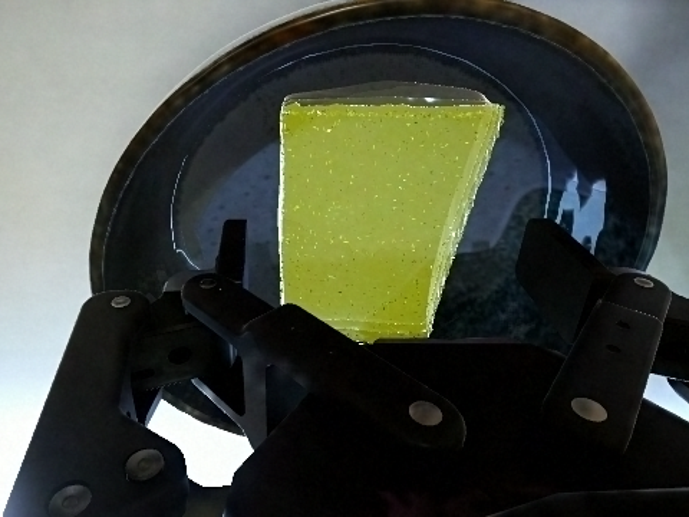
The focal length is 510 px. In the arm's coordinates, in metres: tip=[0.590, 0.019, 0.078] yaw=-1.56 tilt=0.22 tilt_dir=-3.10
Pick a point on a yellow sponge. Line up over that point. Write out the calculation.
Yellow sponge: pixel (386, 168)
Going straight down, the gripper lands at: (371, 205)
Gap right in the image: about 0.003 m
Gap up in the image: about 0.016 m
Image right, in the arm's axes = (cos(yaw), sin(yaw)) = (cos(-1.56), sin(-1.56)) = (0.011, -1.000)
Image up, in the arm's axes = (-sin(yaw), cos(yaw)) = (1.000, 0.011)
Move = gap right * image right + gap up * image up = 0.003 * (0.011, -1.000) + 0.016 * (1.000, 0.011) = (0.016, -0.003) m
Goal = tip + move = (0.590, 0.019) + (0.016, -0.003) = (0.606, 0.016) m
Distance to move = sqrt(0.016^2 + (-0.003)^2) = 0.016 m
Lined up already (within 0.02 m)? 0.016 < 0.02, so yes
